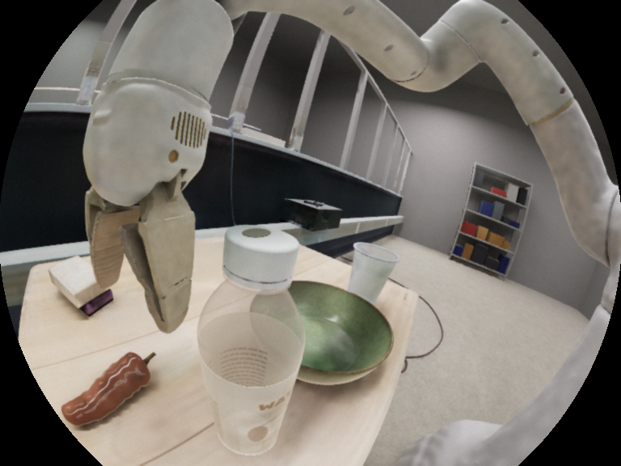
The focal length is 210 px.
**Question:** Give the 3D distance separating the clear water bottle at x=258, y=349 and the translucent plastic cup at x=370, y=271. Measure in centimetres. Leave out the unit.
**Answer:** 34.9

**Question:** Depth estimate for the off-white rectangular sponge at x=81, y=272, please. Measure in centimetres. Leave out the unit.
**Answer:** 19.5

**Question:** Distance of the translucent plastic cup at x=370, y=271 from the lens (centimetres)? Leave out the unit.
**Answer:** 39.6

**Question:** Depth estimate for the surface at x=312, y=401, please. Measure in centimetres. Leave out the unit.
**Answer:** 19.8

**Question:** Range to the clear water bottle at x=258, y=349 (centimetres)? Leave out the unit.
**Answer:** 7.5

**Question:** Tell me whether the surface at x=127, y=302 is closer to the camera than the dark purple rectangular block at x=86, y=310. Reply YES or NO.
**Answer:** NO

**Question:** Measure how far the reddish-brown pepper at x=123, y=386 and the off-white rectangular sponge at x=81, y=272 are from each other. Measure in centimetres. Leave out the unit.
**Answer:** 21.5

